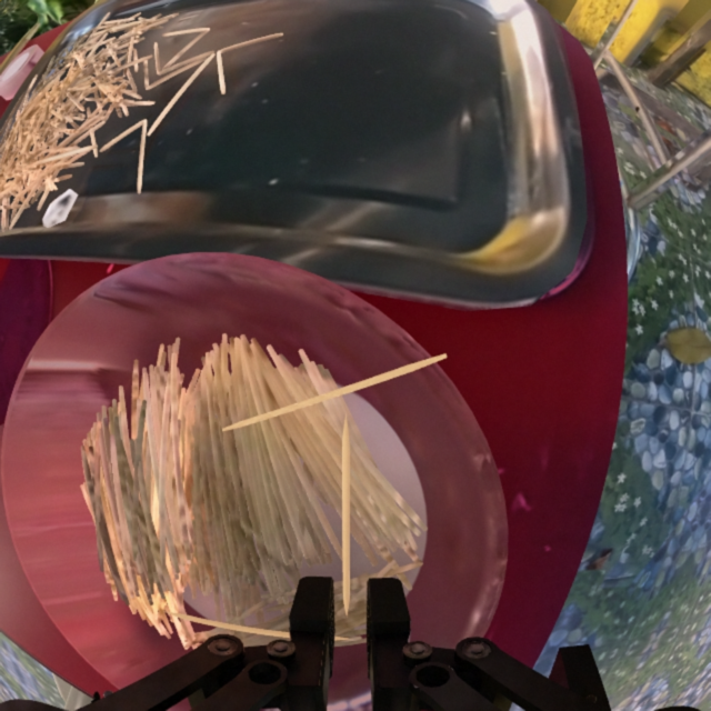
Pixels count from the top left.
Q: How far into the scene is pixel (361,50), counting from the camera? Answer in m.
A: 0.116 metres.
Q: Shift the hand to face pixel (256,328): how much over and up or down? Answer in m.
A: Left by 0.026 metres, then up by 0.070 metres.
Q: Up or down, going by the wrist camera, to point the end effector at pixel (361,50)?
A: Up.
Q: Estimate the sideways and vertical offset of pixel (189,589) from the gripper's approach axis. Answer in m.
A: Left by 0.056 metres, then down by 0.018 metres.
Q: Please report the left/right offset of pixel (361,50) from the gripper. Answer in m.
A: Right by 0.004 metres.
